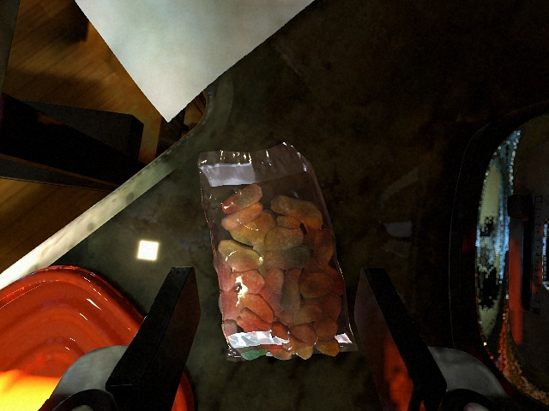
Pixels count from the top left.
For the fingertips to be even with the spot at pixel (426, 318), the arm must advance 6.5 cm.
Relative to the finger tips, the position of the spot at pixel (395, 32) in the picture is higher.
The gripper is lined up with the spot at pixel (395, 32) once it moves 8.6 cm right and 8.4 cm up.
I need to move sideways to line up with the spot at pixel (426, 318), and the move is 10.1 cm right.
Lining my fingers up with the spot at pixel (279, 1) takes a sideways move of 0.3 cm right.
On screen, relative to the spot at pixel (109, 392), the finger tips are higher.
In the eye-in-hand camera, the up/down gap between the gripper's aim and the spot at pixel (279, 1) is 10.4 cm up.
